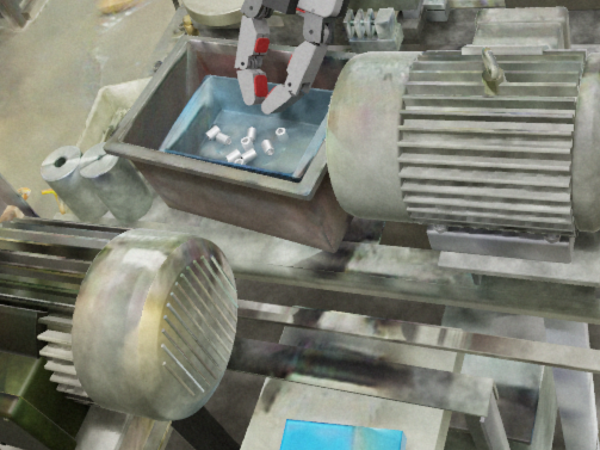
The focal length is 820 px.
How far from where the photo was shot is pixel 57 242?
0.936 meters

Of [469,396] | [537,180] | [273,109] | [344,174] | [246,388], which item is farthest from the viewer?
[246,388]

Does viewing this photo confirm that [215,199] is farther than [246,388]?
No

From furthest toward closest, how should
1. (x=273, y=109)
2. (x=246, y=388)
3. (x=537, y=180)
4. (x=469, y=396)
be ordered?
(x=246, y=388)
(x=273, y=109)
(x=469, y=396)
(x=537, y=180)

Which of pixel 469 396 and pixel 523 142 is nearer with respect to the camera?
pixel 523 142

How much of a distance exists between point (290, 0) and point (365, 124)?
0.855ft

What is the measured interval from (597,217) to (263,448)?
0.484 m

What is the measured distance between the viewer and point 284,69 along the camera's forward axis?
1.220m

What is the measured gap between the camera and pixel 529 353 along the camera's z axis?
3.218ft

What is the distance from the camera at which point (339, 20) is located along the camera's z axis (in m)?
1.263

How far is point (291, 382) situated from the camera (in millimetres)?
1069

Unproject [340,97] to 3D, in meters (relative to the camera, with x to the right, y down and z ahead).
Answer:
(0.045, -0.142, 0.910)

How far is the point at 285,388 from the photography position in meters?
1.066

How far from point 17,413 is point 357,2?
711 mm

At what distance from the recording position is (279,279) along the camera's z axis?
1.199m

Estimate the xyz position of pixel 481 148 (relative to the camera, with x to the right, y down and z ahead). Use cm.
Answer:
(18.5, -7.8, 83.9)

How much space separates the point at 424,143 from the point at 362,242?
0.306m

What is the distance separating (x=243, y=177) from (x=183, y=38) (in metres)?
0.339

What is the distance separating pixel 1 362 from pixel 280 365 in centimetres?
35.1

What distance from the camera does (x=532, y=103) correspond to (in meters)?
0.825

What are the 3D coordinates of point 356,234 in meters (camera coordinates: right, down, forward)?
(0.079, 0.013, 1.158)

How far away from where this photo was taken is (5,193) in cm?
124.0

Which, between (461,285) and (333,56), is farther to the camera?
(333,56)
